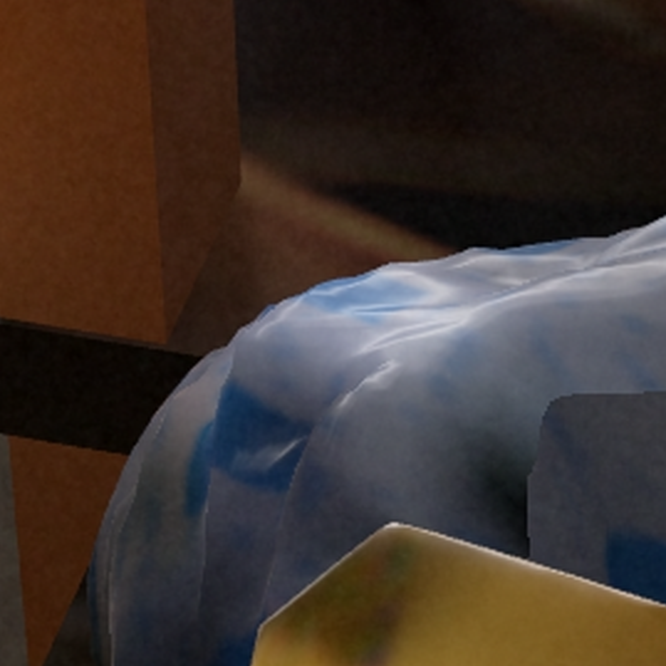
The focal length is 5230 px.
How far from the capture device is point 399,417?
3.022 ft

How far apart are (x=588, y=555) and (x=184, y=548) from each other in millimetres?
72

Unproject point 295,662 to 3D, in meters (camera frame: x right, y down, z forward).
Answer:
(-0.006, 0.054, 0.850)

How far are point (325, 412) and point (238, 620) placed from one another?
4.2 cm

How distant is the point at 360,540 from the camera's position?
2.955 ft

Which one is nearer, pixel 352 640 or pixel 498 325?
pixel 352 640

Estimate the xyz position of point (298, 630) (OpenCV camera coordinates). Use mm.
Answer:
(-6, 49, 856)

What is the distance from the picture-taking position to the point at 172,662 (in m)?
0.92

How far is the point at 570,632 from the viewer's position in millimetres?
822

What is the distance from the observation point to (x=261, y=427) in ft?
3.07

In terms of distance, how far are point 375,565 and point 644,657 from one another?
0.06m

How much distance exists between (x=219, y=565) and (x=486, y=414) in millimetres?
55

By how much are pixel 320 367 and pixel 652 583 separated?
7.2 centimetres

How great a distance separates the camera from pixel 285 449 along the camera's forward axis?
930 millimetres

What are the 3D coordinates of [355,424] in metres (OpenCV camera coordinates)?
(0.004, 0.016, 0.919)

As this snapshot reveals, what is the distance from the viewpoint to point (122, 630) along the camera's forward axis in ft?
3.06

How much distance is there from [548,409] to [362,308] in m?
0.04

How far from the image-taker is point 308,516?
35.66 inches

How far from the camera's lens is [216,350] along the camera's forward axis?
3.289 feet
